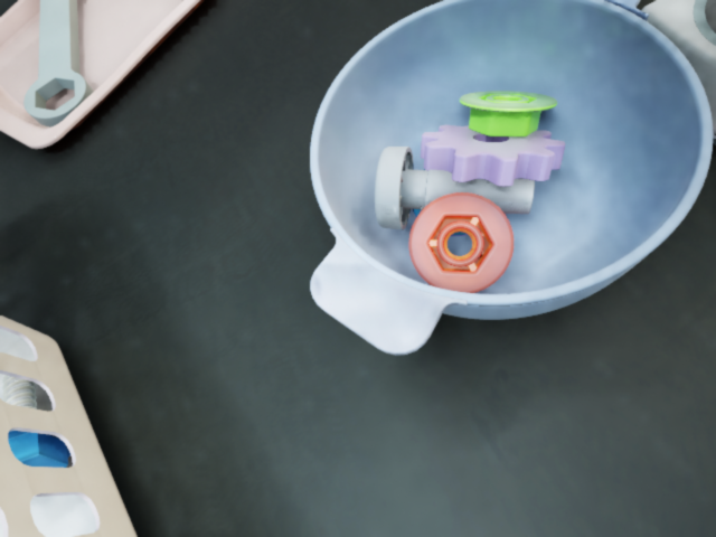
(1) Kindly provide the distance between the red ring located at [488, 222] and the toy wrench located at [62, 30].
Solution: ~30.9 centimeters
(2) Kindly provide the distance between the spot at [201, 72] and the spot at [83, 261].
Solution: ~13.1 centimeters
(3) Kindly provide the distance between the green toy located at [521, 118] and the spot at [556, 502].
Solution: ~13.5 centimeters
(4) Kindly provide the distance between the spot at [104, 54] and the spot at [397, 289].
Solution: ~28.4 centimeters
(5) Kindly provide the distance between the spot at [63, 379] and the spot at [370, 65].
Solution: ~18.5 centimeters
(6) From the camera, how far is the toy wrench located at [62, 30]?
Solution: ~27.8 centimeters
